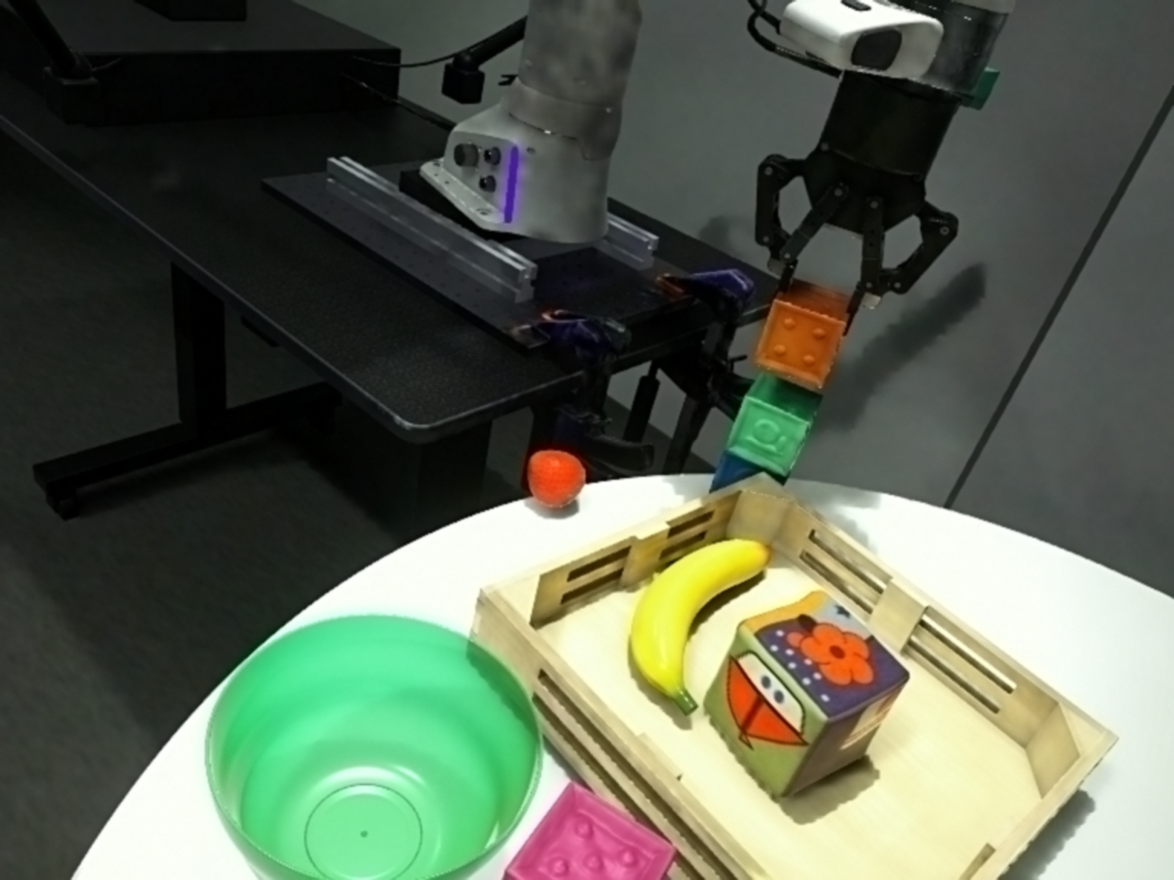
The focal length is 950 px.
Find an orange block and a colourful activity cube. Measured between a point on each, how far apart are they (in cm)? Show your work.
Orange block: pixel (810, 327), depth ≈ 67.8 cm
Colourful activity cube: pixel (818, 659), depth ≈ 54.9 cm
Offset in the image plane ≈ 20.8 cm
Depth offset = 67.8 − 54.9 = 12.9 cm
Straight-line distance = √(offset in the image plane² + depth offset²) = √(20.8² + 12.9²) = 24.5 cm
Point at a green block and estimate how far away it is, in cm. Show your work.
Position in the image: (788, 408)
Edges: (755, 464), (790, 382)
Span in the image = √((790 − 755)² + (464 − 382)²) = 89 px
Real span ≈ 7.4 cm
Distance = focal length × real span ÷ span in the image = 950 × 7.4 ÷ 89 = 79.0 cm
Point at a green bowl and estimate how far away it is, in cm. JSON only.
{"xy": [330, 769], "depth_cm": 50.7}
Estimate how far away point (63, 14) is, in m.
1.268
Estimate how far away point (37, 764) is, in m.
1.261
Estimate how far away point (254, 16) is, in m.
1.464
